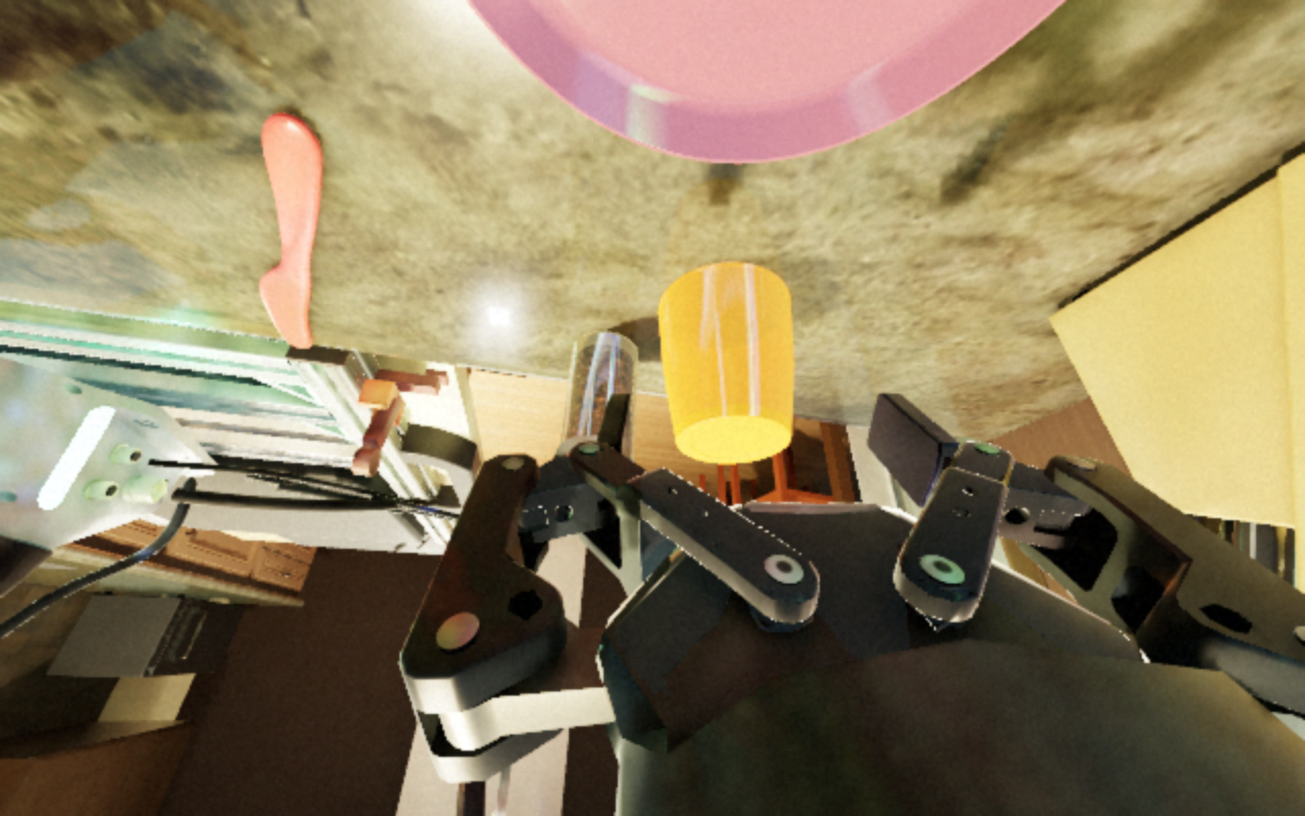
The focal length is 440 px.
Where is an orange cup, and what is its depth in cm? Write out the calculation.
Pixel: (718, 302)
Opposite edges: (725, 261), (725, 463)
Size in pixels = 463 - 261 = 202 px
True size ≈ 10.3 cm
Depth = focal length · true size / size in pixels = 440 · 10.3 / 202 = 22.4 cm
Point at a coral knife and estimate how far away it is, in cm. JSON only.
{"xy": [304, 176], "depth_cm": 18.1}
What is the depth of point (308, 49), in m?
0.146
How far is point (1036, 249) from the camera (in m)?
0.211
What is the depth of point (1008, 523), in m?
0.110
